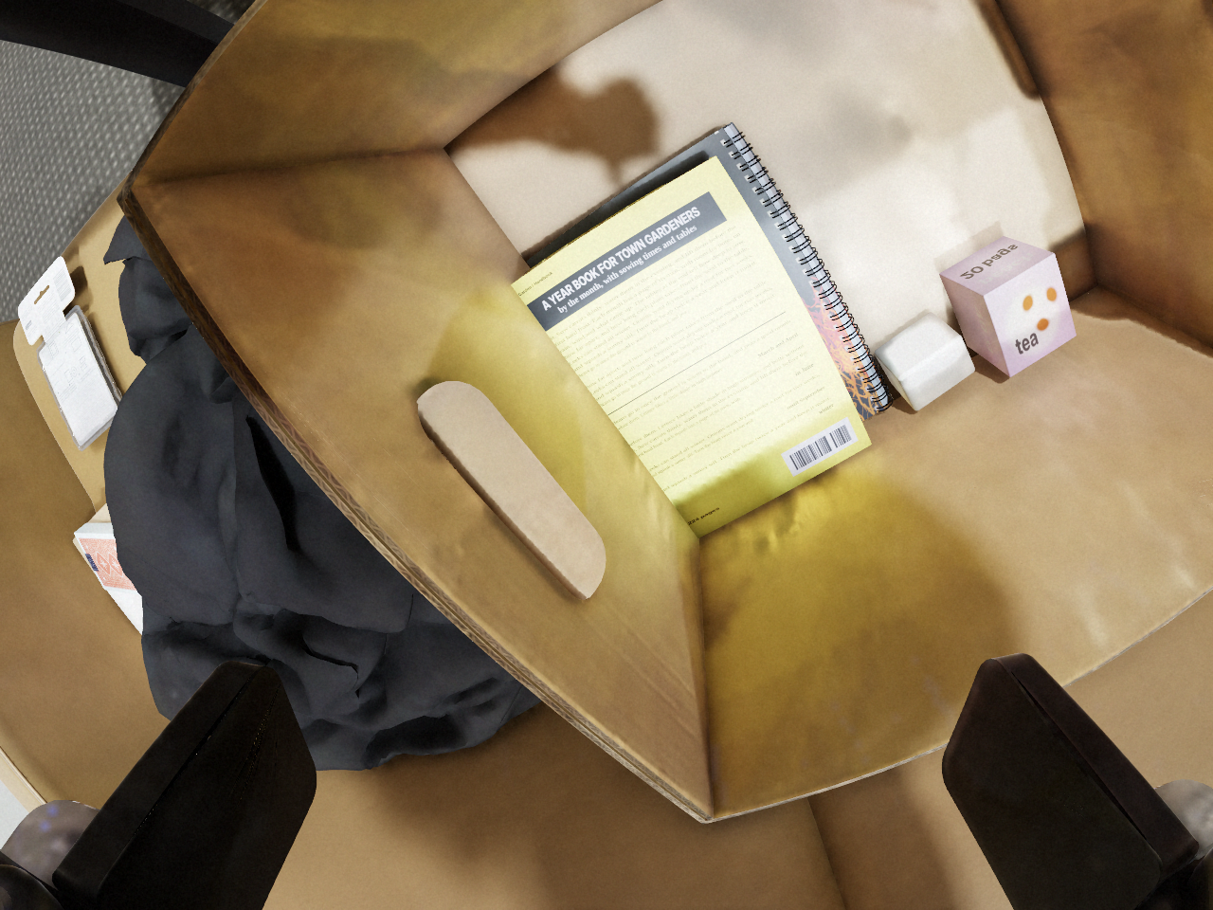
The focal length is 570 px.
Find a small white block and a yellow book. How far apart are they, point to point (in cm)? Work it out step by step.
Small white block: pixel (927, 356), depth ≈ 31.4 cm
Yellow book: pixel (644, 347), depth ≈ 32.8 cm
Offset across the image ≈ 17.9 cm
Depth offset = 32.8 - 31.4 = 1.4 cm
Distance = √(offset across the image² + depth offset²) = √(17.9² + 1.4²) = 18.0 cm
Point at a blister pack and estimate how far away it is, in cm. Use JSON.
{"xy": [81, 371], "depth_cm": 35.9}
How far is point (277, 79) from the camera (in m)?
0.111
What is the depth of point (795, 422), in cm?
34.6
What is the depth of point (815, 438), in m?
0.350
